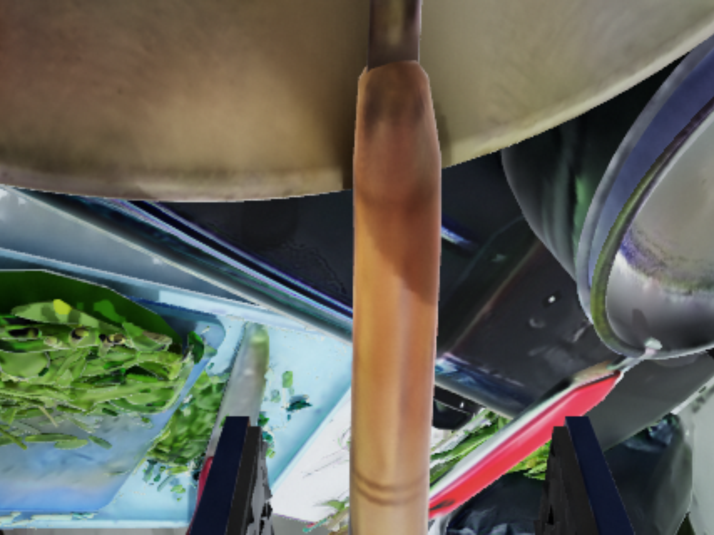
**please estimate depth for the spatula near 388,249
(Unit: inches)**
About 5.5 inches.

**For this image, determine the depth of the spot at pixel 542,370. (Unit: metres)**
Somewhere near 0.426 metres.

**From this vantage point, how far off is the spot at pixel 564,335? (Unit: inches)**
Estimated at 16.2 inches.

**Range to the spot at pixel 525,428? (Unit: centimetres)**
It's 30.6 centimetres away.

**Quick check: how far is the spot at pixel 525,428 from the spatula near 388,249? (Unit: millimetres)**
They're about 190 millimetres apart.

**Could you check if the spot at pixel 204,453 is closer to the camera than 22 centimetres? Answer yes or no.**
No

